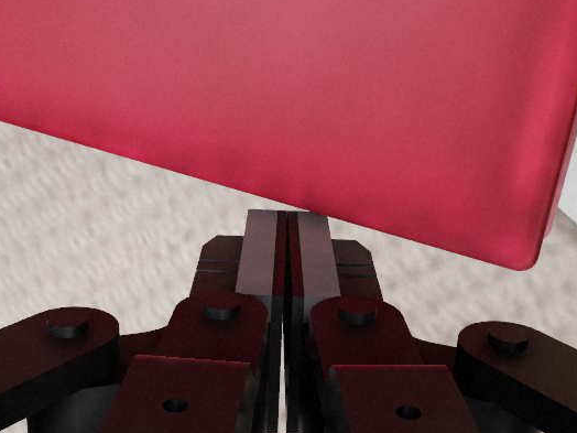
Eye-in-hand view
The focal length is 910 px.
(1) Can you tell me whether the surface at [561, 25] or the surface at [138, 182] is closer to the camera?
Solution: The surface at [561, 25] sits closer.
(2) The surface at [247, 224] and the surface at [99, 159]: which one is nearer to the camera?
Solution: That would be the surface at [247, 224].
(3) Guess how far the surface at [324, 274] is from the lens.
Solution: It's roughly 0.130 m from the lens.
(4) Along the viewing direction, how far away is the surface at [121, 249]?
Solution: Approximately 0.304 m.
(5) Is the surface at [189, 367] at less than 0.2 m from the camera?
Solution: yes
